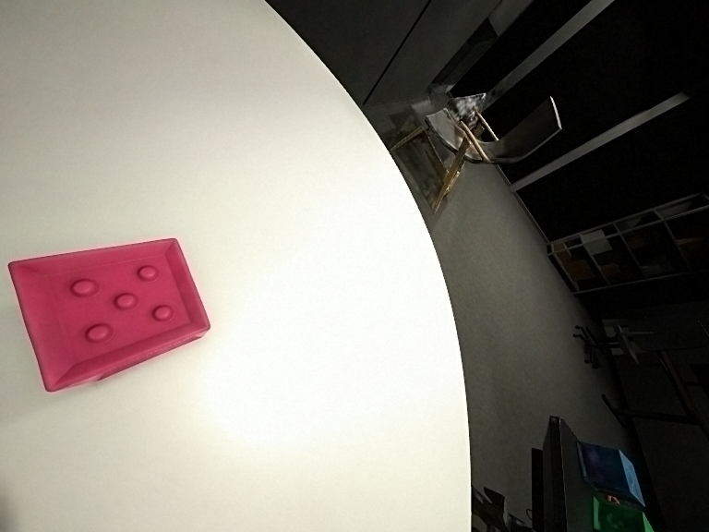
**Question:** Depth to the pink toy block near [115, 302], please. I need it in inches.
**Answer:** 3.9

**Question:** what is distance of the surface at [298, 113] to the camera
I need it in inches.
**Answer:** 11.5

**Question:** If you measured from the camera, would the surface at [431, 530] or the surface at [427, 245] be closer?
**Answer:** surface at [431, 530]

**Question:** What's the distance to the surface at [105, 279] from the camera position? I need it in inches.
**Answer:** 3.9

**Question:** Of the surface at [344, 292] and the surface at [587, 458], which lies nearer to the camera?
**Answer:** surface at [344, 292]

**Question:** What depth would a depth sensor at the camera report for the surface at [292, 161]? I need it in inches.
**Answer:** 10.1

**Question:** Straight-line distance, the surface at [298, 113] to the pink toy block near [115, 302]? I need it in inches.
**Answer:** 11.8

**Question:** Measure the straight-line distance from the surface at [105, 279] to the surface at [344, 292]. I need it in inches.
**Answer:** 6.8

